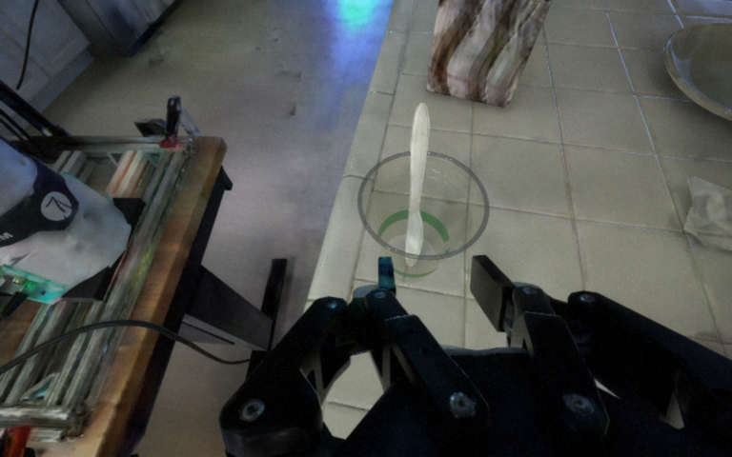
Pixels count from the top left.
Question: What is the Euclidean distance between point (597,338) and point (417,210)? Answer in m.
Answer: 0.171 m

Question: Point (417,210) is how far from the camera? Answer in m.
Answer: 0.275 m

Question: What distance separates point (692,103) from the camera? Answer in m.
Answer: 0.423 m

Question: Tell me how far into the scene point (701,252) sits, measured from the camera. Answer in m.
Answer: 0.317 m

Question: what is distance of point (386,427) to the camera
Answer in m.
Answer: 0.073 m

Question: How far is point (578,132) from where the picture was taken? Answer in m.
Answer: 0.402 m

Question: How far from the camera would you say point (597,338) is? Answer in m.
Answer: 0.120 m

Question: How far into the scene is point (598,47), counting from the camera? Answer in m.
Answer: 0.491 m

